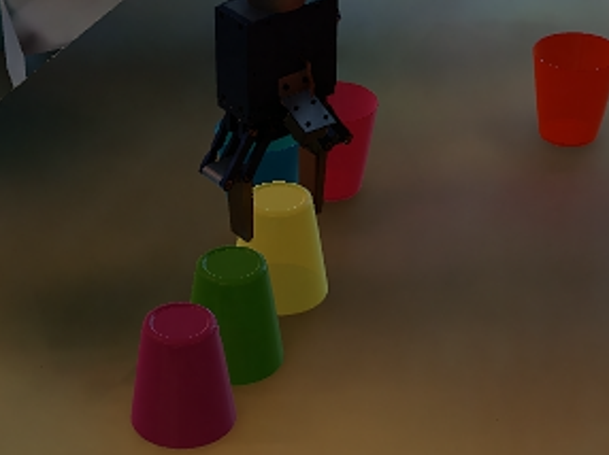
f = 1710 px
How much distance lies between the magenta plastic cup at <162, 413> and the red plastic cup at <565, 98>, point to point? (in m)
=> Roughly 0.54 m in a straight line.
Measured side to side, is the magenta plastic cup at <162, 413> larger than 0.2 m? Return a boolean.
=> False
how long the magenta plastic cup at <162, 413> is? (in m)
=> About 0.10 m.
